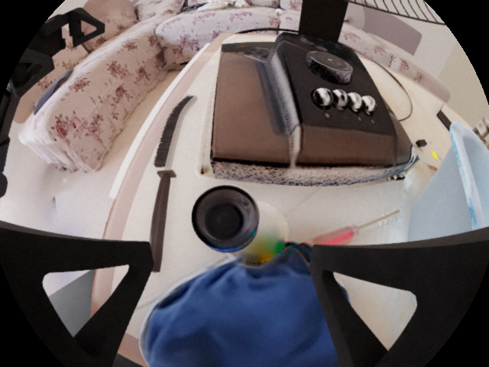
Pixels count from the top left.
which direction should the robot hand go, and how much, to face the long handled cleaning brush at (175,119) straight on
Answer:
Left by 79 mm, up by 105 mm.
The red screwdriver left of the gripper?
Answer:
No.
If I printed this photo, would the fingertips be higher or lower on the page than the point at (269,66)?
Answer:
Lower.
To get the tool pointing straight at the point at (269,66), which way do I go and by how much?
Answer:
Right by 42 mm, up by 187 mm.
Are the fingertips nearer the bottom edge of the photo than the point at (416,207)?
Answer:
Yes.
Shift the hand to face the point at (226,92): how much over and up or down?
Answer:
Left by 13 mm, up by 130 mm.
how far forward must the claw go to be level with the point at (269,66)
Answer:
148 mm.
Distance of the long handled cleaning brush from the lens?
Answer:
200 mm.
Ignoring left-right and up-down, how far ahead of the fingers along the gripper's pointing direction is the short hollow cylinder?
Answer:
67 mm.
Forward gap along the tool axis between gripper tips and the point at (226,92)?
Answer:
118 mm.
